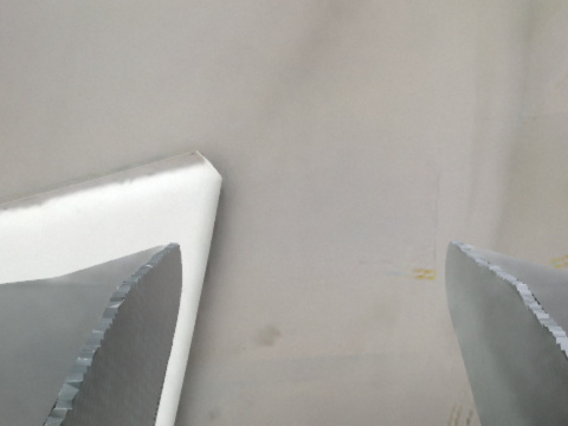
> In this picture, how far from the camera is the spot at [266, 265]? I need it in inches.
around 11.4 in
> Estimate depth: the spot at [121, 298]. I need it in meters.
around 0.075 m
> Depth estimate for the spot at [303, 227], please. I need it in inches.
around 11.3 in
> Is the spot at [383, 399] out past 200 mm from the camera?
yes
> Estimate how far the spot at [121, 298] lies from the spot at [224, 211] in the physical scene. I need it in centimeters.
around 22.9 cm
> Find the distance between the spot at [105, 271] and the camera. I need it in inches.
around 3.5 in
